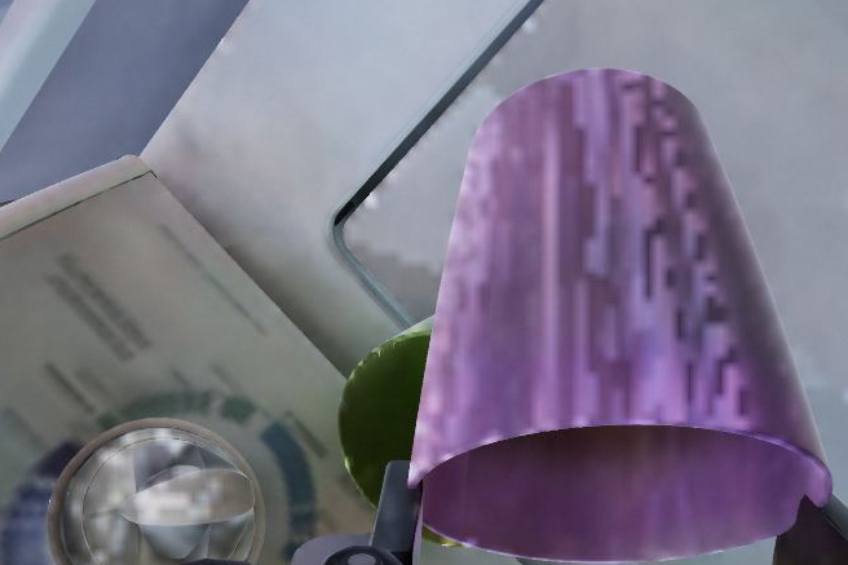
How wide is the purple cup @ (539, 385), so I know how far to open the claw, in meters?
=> 0.064 m.
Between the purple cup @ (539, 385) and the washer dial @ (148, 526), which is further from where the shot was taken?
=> The washer dial.
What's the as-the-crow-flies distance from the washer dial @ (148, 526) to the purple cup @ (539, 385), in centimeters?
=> 17.8 cm.
